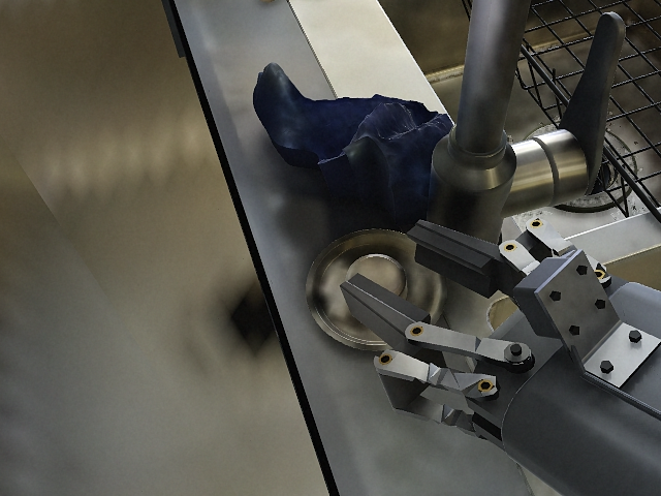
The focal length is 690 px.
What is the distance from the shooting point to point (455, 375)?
284 millimetres

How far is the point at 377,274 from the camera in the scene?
385 mm

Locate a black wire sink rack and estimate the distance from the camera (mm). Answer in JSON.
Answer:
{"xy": [657, 216], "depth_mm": 415}

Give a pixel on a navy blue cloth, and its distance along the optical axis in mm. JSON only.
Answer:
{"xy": [385, 151], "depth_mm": 373}

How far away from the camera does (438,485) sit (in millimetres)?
339

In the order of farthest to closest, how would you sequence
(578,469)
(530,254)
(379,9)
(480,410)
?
(379,9) > (530,254) > (480,410) > (578,469)

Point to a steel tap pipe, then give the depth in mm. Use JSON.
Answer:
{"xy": [494, 79], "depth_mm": 299}

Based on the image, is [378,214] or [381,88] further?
[381,88]

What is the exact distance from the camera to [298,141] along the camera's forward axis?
43.7 centimetres

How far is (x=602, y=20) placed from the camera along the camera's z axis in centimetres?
32.5

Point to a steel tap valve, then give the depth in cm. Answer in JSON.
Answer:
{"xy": [580, 138], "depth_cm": 36.9}

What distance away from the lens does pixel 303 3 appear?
560 millimetres

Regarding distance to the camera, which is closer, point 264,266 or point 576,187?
point 576,187

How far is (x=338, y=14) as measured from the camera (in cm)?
54.9

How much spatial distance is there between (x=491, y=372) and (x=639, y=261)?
0.612 feet

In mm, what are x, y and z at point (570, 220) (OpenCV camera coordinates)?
(223, -25, 634)

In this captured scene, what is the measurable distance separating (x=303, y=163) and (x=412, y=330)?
0.599 ft

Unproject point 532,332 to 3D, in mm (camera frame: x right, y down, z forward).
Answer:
(86, 36, 291)

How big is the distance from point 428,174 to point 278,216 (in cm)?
10.5

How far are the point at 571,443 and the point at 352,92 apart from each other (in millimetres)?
323

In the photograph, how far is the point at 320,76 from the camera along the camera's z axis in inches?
20.15
